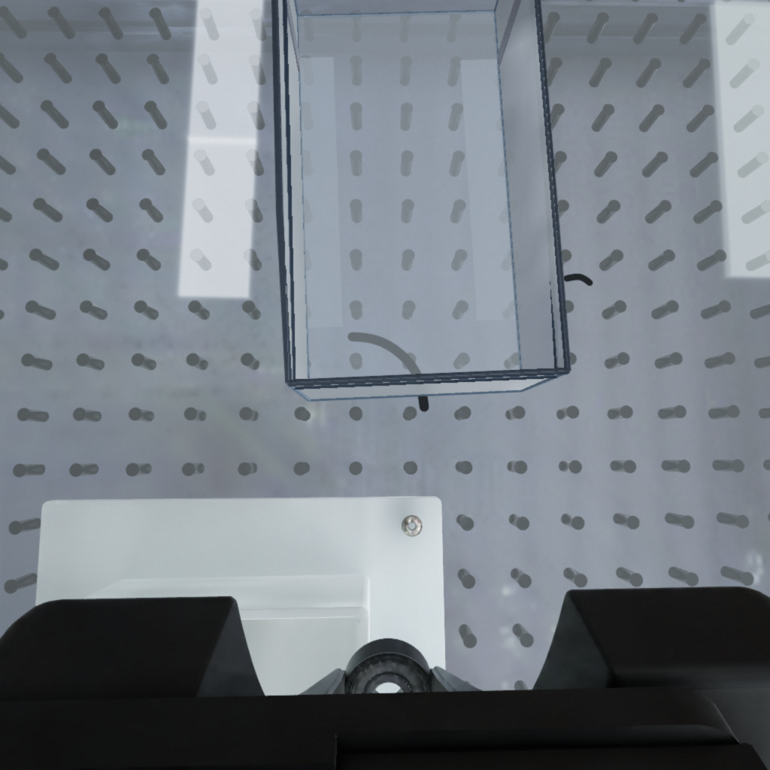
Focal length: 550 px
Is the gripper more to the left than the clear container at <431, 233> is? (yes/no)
yes
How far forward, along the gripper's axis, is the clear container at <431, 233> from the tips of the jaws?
0.160 m
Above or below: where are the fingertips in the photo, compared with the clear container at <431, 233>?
below
